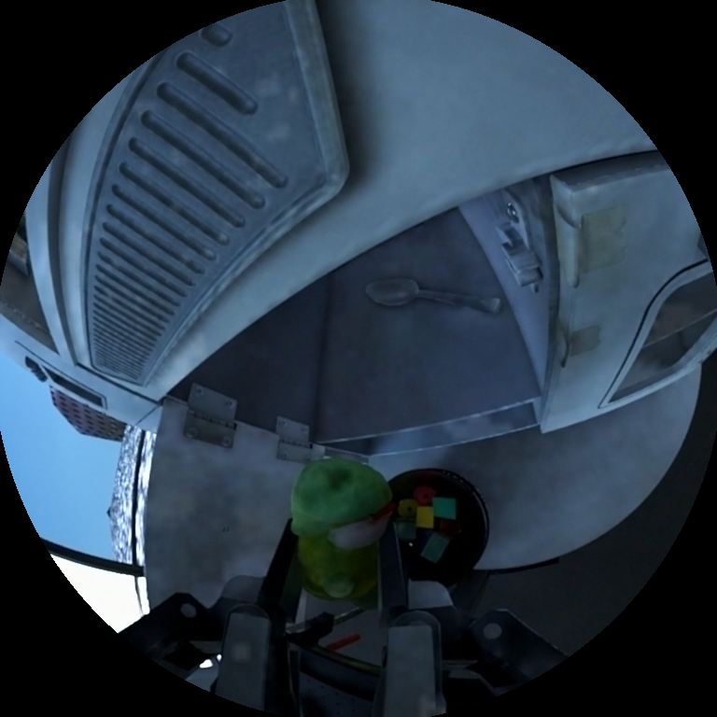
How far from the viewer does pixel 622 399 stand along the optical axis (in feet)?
0.49

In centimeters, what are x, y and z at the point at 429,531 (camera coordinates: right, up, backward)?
(10.1, -24.5, -28.8)

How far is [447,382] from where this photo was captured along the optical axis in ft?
0.70

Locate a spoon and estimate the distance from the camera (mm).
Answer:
(388, 291), 305 mm

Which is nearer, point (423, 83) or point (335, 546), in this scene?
point (423, 83)

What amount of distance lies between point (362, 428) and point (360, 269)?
242 mm

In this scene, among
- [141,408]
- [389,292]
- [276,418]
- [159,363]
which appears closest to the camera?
[159,363]

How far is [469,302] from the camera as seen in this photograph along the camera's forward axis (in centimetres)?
22.8

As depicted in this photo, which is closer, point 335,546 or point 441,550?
point 335,546

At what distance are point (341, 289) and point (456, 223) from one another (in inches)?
7.78

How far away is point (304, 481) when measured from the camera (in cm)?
6.7

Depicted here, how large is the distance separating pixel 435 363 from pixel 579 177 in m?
0.21

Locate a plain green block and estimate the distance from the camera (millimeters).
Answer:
(445, 504), 279 millimeters

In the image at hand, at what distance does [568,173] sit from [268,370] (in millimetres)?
270

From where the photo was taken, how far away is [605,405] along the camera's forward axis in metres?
0.16

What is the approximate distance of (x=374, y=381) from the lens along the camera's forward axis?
26.3 cm

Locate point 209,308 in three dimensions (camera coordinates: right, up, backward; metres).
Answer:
(-0.044, 0.015, -0.065)

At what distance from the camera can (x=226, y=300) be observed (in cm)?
6.2

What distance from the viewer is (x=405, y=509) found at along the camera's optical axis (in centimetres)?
32.0

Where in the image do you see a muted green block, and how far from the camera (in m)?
[440, 542], 0.253 m

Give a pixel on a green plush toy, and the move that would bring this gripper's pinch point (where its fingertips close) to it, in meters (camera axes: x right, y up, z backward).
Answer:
(336, 528), offset (-0.001, 0.011, 0.010)
